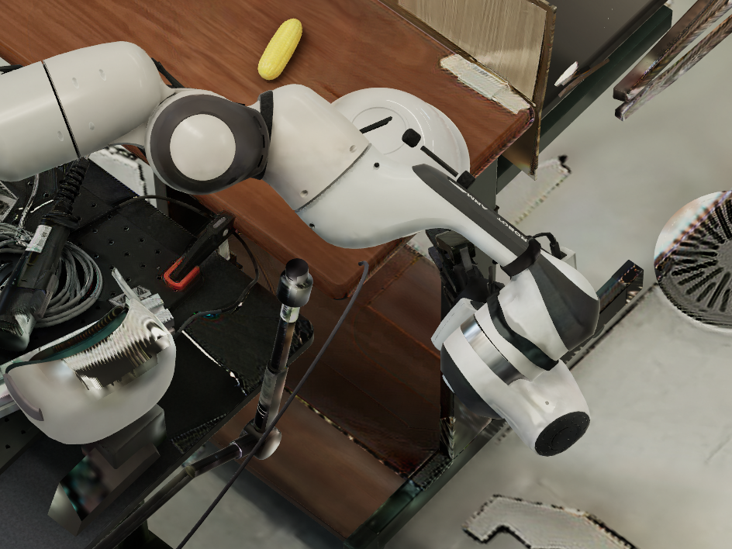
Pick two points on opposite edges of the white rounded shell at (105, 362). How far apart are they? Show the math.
True size ≈ 17.7 cm
Edges: (37, 426), (156, 316)
Apparent size = √((156 − 37)² + (426 − 316)²) = 162 px
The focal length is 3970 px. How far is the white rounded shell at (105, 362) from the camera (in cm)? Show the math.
Depth = focal length × true size ÷ apparent size = 3970 × 17.7 ÷ 162 = 433.8 cm
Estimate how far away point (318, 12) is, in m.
4.701
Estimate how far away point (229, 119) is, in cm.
410.0
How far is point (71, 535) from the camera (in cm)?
437.1
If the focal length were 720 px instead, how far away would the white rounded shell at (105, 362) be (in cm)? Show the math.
Depth = focal length × true size ÷ apparent size = 720 × 17.7 ÷ 162 = 78.7 cm
